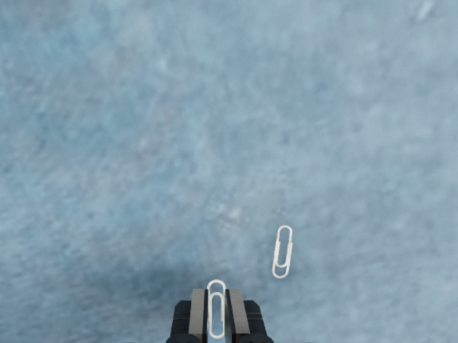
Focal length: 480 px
Tell me how far into the scene the paper clip at x=287, y=256 sits, measured from the camera. Answer in a sentence.
=> In camera coordinates, the paper clip at x=287, y=256 has a depth of 0.236 m.
How much should the claw move across and up or down to aim at the paper clip at x=287, y=256? Answer in a sentence.
=> The horizontal and vertical correction to target the paper clip at x=287, y=256 is 0.036 m right and 0.011 m up.
